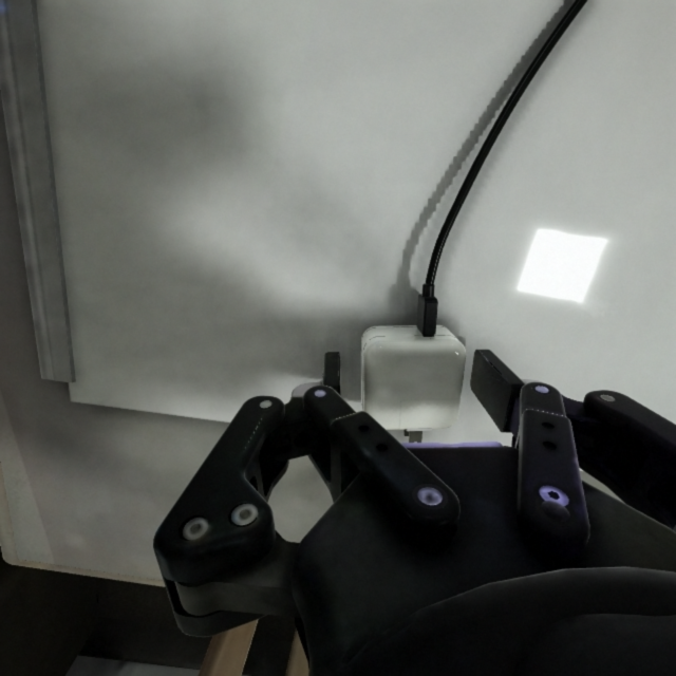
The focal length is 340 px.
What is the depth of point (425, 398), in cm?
15.2
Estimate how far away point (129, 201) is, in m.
0.149
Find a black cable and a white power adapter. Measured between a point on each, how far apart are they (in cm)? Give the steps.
Black cable: at (531, 69), depth ≈ 12.8 cm
White power adapter: at (397, 398), depth ≈ 15.2 cm
Difference across the image ≈ 13.7 cm
Depth difference = 15.2 - 12.8 = 2.4 cm
Total distance = sqrt(difference across the image^2 + depth difference^2) = sqrt(13.7^2 + 2.4^2) = 13.9 cm
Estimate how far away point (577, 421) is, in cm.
11.3
